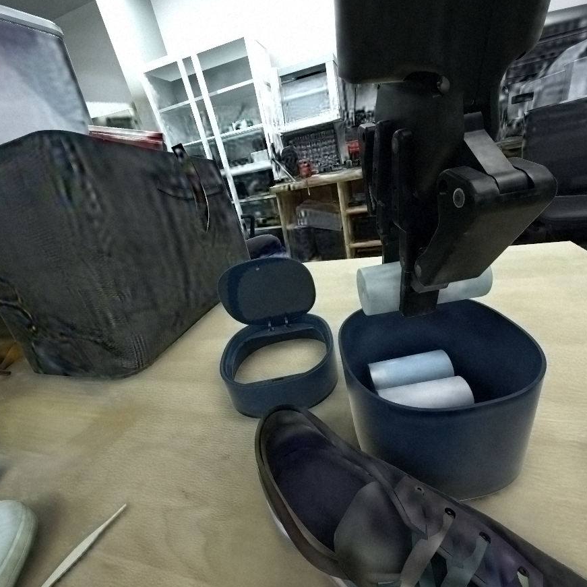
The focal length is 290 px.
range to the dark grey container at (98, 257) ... 35.1 cm
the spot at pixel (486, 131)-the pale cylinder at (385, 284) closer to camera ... the spot at pixel (486, 131)
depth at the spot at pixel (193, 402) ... 34.8 cm
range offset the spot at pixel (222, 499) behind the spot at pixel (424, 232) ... 10.2 cm
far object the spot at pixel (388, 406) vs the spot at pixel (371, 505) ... the spot at pixel (388, 406)
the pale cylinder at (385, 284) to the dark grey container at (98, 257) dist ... 34.0 cm
